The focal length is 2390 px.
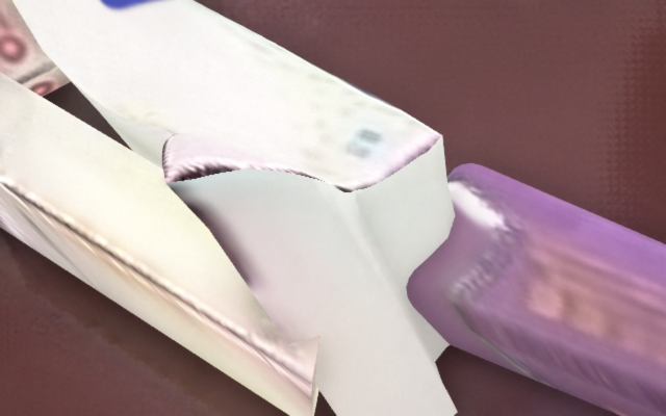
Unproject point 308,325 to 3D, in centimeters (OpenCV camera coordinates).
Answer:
(-0.8, 3.7, 75.6)

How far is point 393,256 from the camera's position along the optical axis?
2.555ft

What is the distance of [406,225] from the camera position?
77.8 centimetres

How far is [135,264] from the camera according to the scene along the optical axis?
770mm

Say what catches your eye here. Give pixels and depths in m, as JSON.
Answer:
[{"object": "white tissue pack", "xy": [267, 171], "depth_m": 0.721}]

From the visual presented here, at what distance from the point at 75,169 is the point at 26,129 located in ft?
0.073

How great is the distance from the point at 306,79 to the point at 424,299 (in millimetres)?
83

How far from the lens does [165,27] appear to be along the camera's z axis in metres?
0.790

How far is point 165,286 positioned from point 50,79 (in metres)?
0.108

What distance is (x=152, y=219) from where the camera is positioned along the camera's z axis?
777 millimetres

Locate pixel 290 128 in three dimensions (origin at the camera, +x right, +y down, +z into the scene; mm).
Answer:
(-14, -26, 782)

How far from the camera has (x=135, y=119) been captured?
776 mm

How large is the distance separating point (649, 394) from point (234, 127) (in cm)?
15.9

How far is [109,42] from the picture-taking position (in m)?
0.789

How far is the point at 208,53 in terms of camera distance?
0.791 metres
